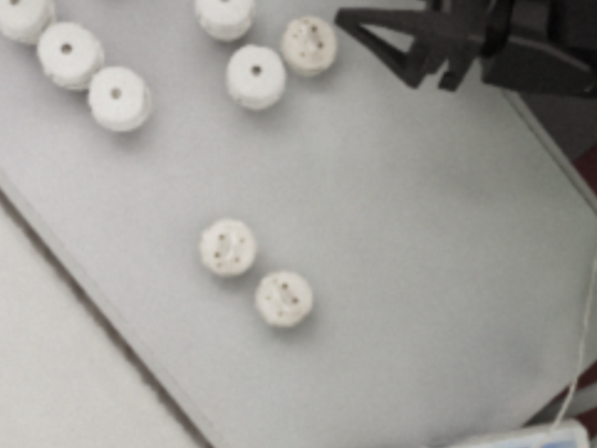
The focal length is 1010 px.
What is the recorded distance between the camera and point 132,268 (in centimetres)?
88.9

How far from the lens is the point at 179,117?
90.1 cm

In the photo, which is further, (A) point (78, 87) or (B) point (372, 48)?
(A) point (78, 87)

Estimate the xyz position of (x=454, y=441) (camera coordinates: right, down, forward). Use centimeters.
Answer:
(13.8, 19.4, 88.0)

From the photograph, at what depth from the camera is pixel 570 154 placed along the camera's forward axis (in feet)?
4.652

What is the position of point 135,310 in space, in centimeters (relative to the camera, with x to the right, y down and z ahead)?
(-14.1, 7.6, 88.7)

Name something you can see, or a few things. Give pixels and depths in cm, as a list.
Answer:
- lamp holder (100, 102): 83.5 cm

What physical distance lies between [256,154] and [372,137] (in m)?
0.105

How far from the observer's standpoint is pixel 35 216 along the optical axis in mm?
888

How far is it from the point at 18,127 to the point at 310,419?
35.7 centimetres

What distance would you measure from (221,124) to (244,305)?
0.160 metres

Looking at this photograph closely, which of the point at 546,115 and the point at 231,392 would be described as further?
the point at 546,115

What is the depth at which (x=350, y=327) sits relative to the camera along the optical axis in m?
0.895

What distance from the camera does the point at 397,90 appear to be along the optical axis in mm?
913

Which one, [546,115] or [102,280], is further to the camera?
[546,115]

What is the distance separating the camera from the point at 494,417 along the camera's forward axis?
0.896 metres

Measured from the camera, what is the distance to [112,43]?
0.903 m

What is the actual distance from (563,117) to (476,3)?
2.434 ft
